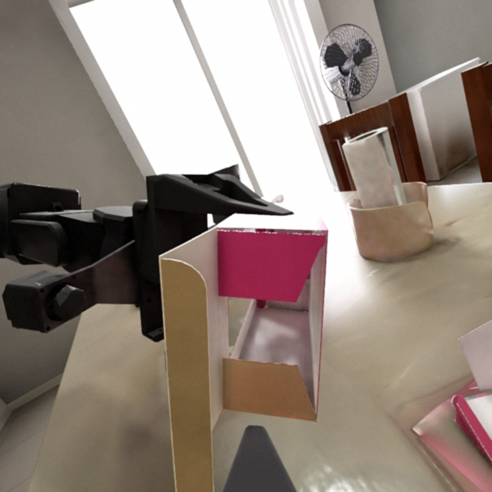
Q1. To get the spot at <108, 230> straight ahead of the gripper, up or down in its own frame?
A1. Up

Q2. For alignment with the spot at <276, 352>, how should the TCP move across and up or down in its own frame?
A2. Right: 0.02 metres, down: 0.04 metres

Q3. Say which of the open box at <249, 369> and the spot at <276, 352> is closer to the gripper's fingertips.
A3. The open box at <249, 369>

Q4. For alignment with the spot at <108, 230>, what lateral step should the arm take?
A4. Left: 0.11 metres

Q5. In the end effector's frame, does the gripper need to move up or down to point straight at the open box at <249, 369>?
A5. Down

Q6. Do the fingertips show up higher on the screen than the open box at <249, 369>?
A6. No

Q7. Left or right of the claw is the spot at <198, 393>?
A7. Left

